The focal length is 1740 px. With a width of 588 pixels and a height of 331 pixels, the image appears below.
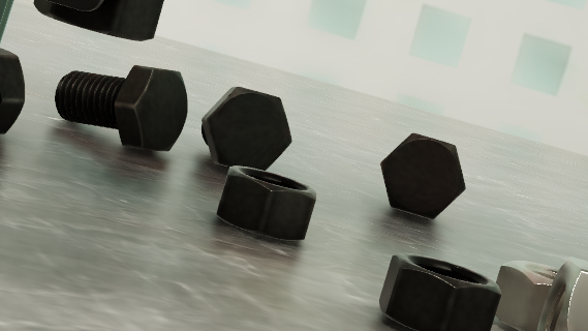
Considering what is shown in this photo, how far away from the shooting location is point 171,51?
814 millimetres

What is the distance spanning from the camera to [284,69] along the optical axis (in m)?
0.94

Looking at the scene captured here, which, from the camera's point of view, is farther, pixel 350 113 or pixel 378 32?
pixel 378 32

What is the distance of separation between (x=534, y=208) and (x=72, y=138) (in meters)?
0.21

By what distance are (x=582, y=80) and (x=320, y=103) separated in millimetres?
247

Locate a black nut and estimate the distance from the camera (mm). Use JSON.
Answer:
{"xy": [457, 295], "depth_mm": 329}

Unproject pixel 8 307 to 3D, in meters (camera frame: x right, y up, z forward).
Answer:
(-0.044, -0.022, 0.267)

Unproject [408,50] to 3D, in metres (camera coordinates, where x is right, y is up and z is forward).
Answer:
(0.063, 0.063, 0.949)

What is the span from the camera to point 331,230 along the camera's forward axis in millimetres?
429

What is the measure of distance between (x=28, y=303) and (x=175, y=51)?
0.55 meters

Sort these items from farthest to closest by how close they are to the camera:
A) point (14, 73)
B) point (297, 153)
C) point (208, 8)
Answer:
point (208, 8) → point (297, 153) → point (14, 73)

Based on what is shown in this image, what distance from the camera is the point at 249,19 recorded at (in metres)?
0.93

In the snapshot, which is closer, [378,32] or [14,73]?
[14,73]

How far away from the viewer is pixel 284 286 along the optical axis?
1.129 feet

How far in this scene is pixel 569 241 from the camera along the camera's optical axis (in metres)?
0.55

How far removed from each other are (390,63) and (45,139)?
52.4 centimetres

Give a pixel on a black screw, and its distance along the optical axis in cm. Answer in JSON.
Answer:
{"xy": [159, 102], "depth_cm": 46.3}

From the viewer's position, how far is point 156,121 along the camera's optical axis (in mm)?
463

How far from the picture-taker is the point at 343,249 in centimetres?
40.6
